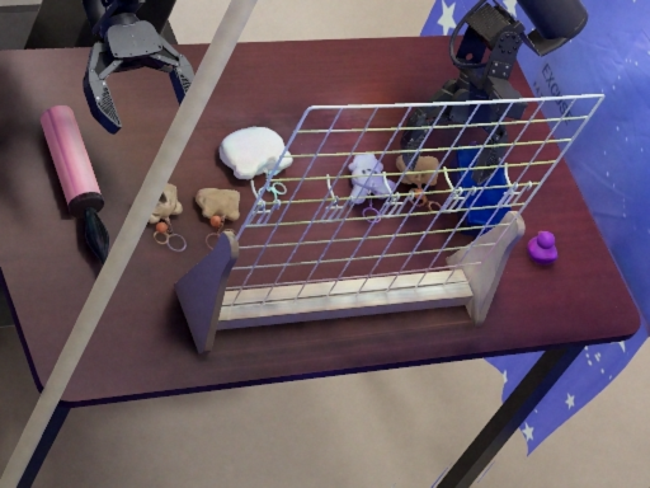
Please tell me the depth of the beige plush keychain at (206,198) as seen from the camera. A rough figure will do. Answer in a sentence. The beige plush keychain at (206,198) lies at roughly 3.0 m from the camera.
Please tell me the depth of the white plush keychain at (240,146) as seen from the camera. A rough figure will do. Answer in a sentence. The white plush keychain at (240,146) lies at roughly 3.1 m from the camera.
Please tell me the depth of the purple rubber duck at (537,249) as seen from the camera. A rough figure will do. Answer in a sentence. The purple rubber duck at (537,249) lies at roughly 3.2 m from the camera.
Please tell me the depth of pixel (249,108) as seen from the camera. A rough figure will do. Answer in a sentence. Pixel (249,108) lies at roughly 3.2 m from the camera.
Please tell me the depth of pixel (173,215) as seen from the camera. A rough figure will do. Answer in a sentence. Pixel (173,215) lies at roughly 3.0 m from the camera.
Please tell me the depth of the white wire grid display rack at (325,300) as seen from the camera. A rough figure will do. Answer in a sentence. The white wire grid display rack at (325,300) lies at roughly 3.0 m from the camera.
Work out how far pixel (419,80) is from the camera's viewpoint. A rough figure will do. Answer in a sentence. The distance between the lens and pixel (419,80) is 3.4 m.
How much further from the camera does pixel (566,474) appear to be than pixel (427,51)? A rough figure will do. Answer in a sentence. The camera's distance to pixel (566,474) is greater than its distance to pixel (427,51) by 0.6 m.
